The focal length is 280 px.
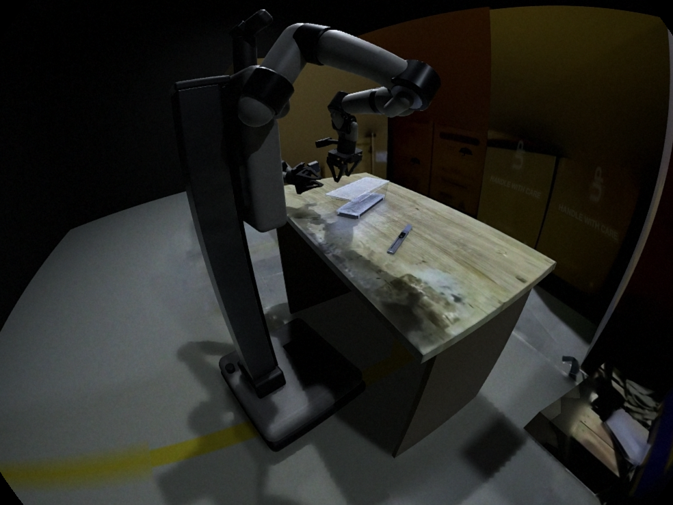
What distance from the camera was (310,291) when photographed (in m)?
1.624

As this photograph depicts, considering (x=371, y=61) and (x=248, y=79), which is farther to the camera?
(x=248, y=79)

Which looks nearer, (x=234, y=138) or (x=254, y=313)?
(x=234, y=138)

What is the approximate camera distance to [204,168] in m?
0.547

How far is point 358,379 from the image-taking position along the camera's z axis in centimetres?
102.3

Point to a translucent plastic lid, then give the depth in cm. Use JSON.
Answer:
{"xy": [360, 187], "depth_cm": 99.5}

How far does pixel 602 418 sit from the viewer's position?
62.4 centimetres

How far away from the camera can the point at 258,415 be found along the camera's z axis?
85.7 centimetres

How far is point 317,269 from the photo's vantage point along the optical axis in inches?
62.15

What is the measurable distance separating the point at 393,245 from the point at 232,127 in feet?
1.687

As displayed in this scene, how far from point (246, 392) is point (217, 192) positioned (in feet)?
2.528

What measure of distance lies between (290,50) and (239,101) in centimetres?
14.3

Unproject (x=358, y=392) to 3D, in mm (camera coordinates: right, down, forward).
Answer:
(93, 586, 1054)

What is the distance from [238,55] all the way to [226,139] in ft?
0.696

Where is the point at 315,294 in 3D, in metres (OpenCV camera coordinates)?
(-0.126, 0.254, 1.655)

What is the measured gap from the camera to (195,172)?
538 millimetres

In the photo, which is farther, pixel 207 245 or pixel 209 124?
pixel 207 245

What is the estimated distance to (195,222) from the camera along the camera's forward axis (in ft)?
2.101
